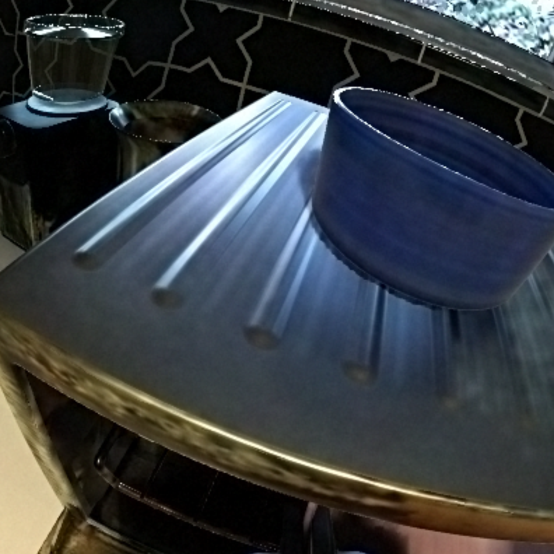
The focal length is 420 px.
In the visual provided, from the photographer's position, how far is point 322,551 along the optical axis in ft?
0.356

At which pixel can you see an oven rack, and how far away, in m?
(211,526), 0.158 m

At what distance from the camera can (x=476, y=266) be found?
0.393ft

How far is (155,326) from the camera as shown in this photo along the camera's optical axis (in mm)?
105

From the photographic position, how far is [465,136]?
0.613 ft

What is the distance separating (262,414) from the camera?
0.093 m

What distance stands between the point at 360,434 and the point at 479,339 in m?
0.065

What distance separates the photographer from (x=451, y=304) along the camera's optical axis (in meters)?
0.132

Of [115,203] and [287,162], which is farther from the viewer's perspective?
[287,162]

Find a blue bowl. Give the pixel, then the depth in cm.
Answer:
(412, 164), 10.9 cm

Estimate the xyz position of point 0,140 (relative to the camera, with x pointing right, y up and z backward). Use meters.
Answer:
(-0.296, 0.134, -0.356)

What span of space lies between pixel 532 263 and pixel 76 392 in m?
0.147

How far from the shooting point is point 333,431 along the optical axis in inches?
3.67

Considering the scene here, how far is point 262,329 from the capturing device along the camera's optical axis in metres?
0.113

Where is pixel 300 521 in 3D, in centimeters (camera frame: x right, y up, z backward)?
(0.7, -8.4, -12.5)

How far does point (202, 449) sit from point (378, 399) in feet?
0.152

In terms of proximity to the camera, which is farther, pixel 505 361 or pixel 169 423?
pixel 505 361

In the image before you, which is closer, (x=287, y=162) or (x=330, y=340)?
(x=330, y=340)

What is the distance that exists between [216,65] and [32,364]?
1.508 feet
